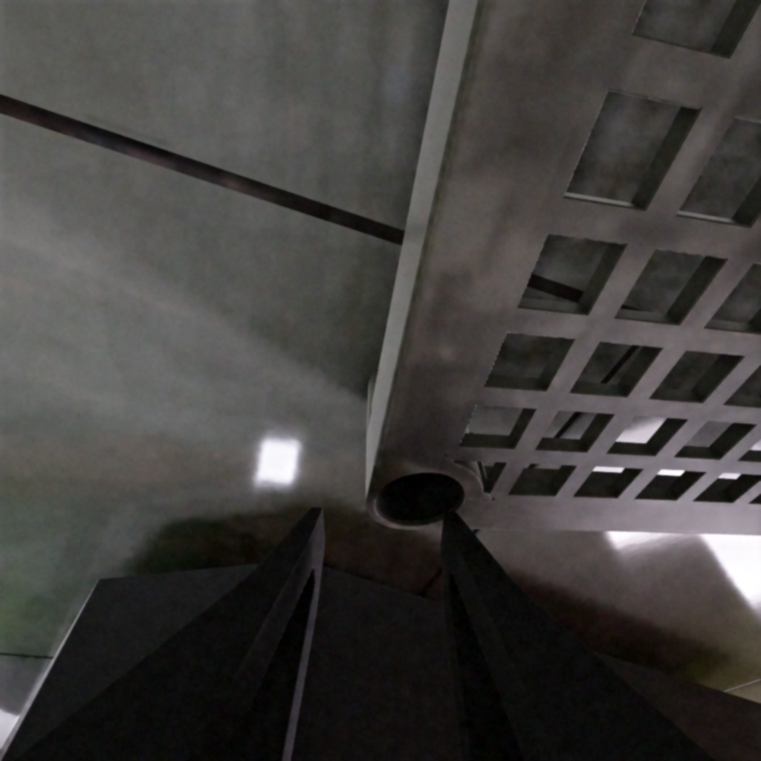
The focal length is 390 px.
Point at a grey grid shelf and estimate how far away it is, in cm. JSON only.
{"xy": [447, 287], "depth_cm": 6.8}
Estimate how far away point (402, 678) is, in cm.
14.8
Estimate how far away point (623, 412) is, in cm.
9.2
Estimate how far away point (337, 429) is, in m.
0.160
